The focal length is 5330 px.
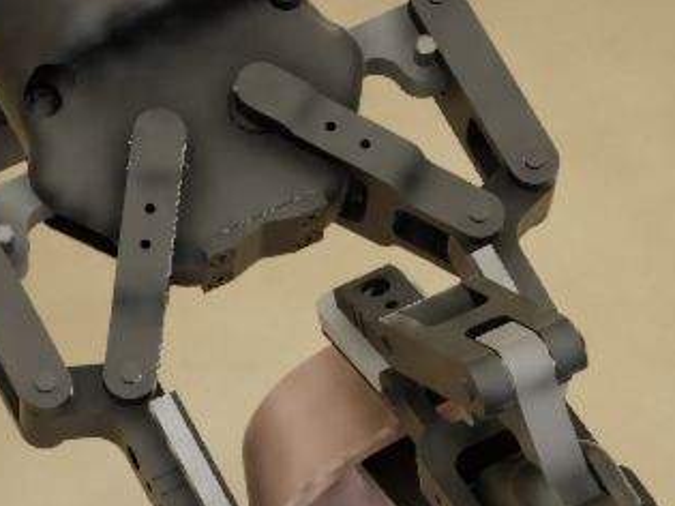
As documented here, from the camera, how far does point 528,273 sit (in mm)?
1220

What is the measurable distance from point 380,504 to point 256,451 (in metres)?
0.05

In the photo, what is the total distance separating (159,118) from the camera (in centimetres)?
121.7

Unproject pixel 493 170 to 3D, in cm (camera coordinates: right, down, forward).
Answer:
(3.7, -1.9, 124.7)

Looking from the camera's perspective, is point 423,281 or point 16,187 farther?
point 423,281

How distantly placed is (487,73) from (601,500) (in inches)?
7.13

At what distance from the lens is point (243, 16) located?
1238 mm

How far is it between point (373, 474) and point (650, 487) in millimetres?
340

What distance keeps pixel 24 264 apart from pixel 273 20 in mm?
82

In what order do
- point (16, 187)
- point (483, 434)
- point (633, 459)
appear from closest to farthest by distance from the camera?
point (483, 434) < point (16, 187) < point (633, 459)

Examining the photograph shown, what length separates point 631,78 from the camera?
160.2 cm

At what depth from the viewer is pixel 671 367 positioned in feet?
5.05

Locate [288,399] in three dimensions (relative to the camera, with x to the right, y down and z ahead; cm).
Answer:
(-1.1, 3.3, 119.3)

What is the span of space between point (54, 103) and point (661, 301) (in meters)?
0.37

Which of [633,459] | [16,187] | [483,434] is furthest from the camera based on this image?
[633,459]

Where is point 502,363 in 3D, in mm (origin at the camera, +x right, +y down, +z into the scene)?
(33, 22, 1076)

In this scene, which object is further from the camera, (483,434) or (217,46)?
(217,46)

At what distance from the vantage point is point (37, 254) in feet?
5.12

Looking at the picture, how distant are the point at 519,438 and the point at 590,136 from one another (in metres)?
0.51

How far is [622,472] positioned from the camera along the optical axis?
1.09 meters

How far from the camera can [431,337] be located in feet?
3.61

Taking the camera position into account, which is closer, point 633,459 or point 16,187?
point 16,187

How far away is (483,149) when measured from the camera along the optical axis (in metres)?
1.25
